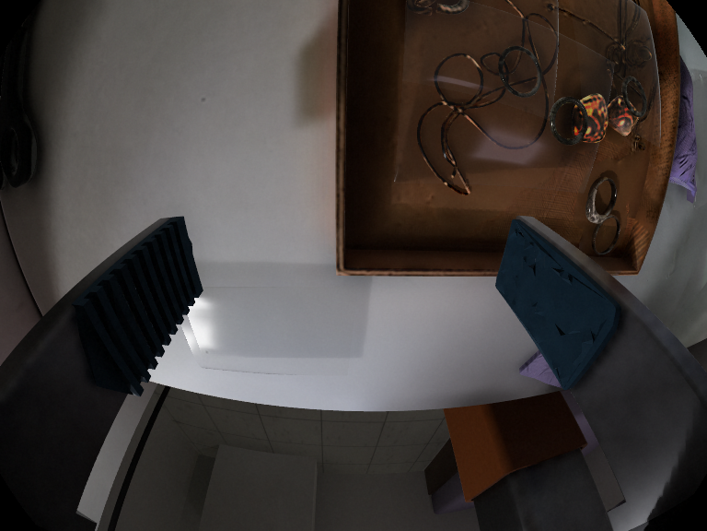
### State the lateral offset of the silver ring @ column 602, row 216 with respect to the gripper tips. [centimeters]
right by 11.9 cm

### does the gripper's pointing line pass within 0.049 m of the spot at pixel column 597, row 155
nope

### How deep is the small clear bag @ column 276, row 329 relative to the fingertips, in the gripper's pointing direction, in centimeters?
~2.4 cm

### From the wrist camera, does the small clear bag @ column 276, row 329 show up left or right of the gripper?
left

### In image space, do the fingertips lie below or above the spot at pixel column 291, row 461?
above

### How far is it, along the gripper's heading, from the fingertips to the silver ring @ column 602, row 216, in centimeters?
~2.5 cm

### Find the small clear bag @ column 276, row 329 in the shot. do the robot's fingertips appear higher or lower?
higher

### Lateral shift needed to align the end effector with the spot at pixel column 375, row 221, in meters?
right by 0.010 m

